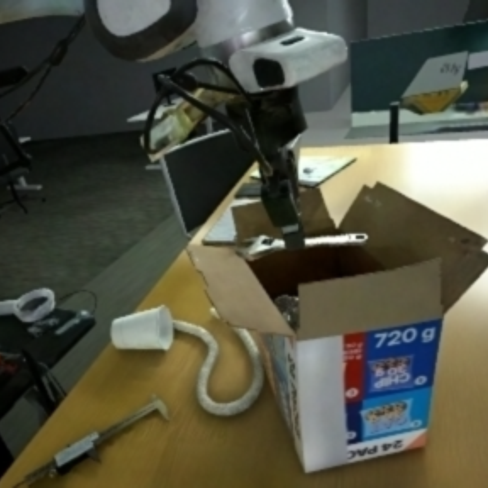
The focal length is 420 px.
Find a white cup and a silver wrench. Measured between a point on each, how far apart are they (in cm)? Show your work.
White cup: at (144, 326), depth ≈ 81.2 cm
Silver wrench: at (260, 248), depth ≈ 48.3 cm
Difference across the image ≈ 23.1 cm
Depth difference = 81.2 − 48.3 = 32.9 cm
Distance = √(difference across the image² + depth difference²) = √(23.1² + 32.9²) = 40.2 cm
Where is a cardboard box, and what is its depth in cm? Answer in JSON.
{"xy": [336, 399], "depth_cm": 50.8}
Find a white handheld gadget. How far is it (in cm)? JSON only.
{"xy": [43, 305], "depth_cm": 98.1}
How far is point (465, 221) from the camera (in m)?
1.07
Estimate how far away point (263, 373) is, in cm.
72.1
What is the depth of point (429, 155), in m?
1.54
